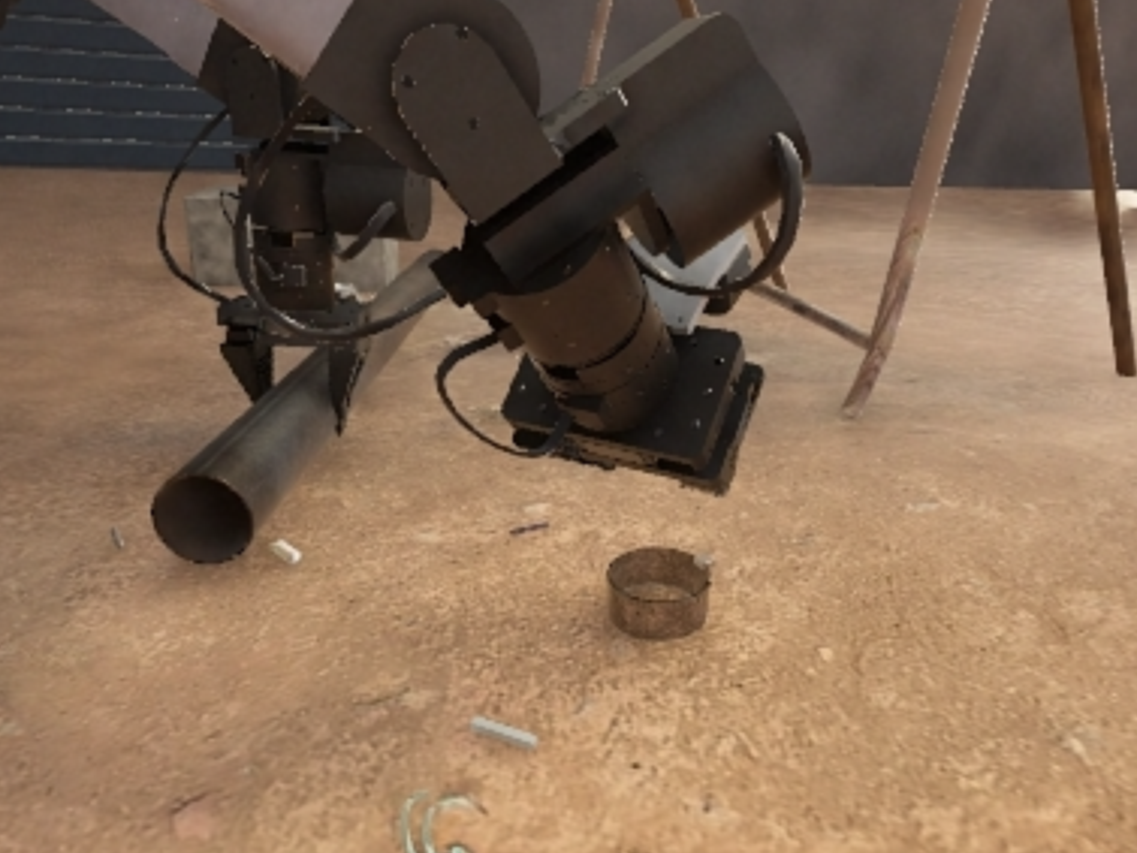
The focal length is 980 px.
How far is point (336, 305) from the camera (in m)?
0.75
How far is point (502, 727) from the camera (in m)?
0.47
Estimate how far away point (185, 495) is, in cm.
60.3
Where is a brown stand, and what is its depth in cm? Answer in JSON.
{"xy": [897, 284], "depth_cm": 87.5}
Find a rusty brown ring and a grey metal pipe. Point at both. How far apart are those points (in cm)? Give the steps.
Rusty brown ring: pixel (668, 625), depth: about 54.2 cm
Grey metal pipe: pixel (257, 477), depth: about 58.4 cm
Gap across the image: about 25.7 cm
Depth gap = 58.4 - 54.2 = 4.2 cm
Straight-line distance = sqrt(gap across the image^2 + depth gap^2) = sqrt(25.7^2 + 4.2^2) = 26.0 cm
